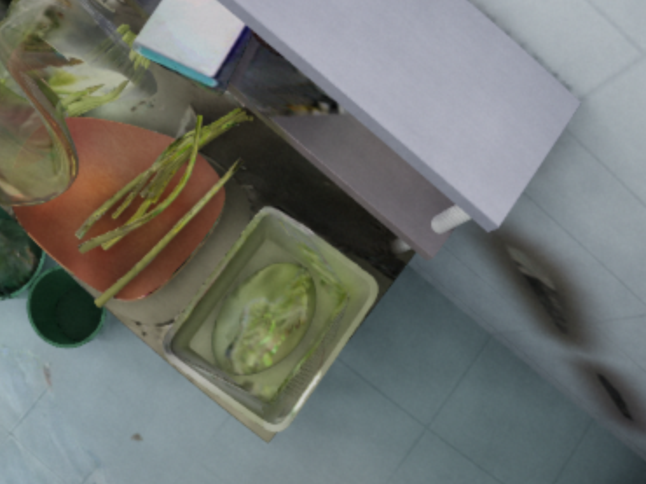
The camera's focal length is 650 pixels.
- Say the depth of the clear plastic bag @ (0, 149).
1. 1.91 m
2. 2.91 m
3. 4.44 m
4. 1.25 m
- 4
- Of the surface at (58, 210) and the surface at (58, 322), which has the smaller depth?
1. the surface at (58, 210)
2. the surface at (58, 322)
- 1
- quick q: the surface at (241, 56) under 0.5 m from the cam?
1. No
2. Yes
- 1
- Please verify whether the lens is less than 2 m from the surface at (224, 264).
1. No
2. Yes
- 2
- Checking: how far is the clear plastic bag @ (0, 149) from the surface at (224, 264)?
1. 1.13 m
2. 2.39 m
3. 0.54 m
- 3
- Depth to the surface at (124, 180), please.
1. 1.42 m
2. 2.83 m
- 1
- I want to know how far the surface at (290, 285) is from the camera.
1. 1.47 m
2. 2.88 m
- 1
